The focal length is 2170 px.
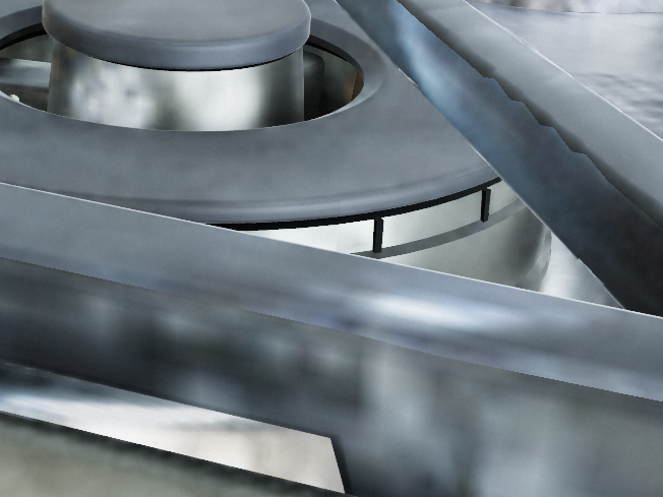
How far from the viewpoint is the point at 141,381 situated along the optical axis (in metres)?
0.17

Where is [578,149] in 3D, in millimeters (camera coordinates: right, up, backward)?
(22, 9, -198)

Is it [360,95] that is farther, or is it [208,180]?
[360,95]

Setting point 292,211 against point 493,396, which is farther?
point 292,211

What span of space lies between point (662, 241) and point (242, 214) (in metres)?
0.10

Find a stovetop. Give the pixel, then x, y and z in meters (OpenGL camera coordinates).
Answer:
(524, 448), at (0.014, -0.014, -0.156)

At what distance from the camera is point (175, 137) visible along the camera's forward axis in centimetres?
29.0

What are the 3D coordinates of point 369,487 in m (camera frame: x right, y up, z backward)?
(0.003, -0.018, -0.162)

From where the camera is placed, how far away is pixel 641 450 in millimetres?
153

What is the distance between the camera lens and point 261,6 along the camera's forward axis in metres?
0.32

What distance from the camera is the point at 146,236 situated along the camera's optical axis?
6.74 inches

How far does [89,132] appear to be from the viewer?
0.29 m

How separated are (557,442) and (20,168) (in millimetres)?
136

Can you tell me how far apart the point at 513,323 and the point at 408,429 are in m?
0.01

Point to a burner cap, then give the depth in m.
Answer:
[124, 11], 0.311 m

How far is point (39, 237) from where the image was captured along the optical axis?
0.17 m

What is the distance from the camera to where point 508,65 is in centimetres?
21.7

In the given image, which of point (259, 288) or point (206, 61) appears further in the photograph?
point (206, 61)
